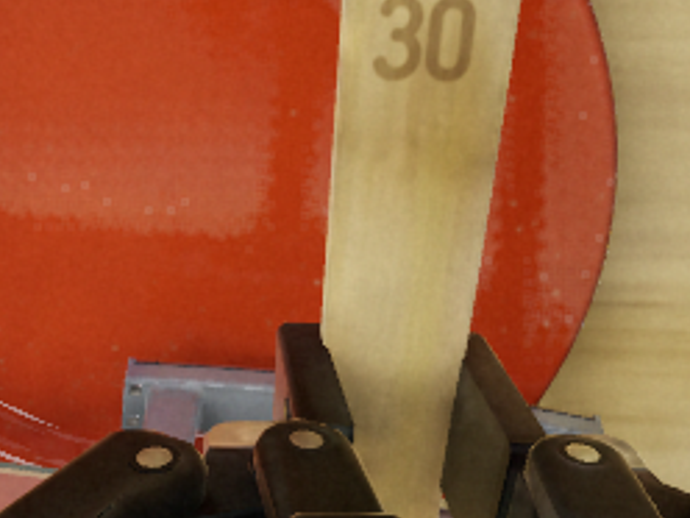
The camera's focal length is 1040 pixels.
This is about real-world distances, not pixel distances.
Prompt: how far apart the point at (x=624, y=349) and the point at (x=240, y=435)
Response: 0.21 meters

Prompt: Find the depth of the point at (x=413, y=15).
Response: 0.14 meters

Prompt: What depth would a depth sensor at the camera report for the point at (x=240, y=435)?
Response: 0.14 meters

